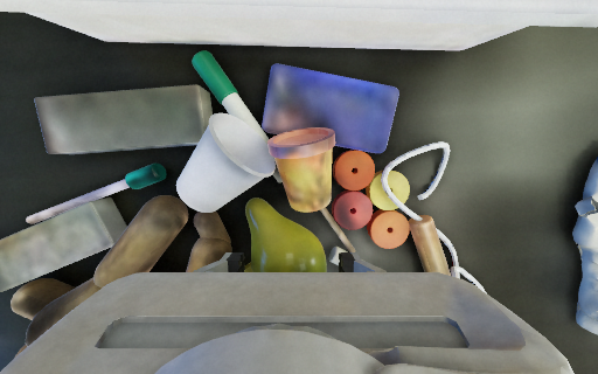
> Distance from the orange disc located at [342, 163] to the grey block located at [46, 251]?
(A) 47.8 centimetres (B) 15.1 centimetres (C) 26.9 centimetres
(C) 26.9 centimetres
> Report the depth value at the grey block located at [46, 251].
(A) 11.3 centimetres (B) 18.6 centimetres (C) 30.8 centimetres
(B) 18.6 centimetres
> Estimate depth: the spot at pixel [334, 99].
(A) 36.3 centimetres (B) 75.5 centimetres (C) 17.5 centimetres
(C) 17.5 centimetres
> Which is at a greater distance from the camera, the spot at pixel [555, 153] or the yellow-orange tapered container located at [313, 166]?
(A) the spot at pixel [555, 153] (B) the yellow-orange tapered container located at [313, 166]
(A) the spot at pixel [555, 153]
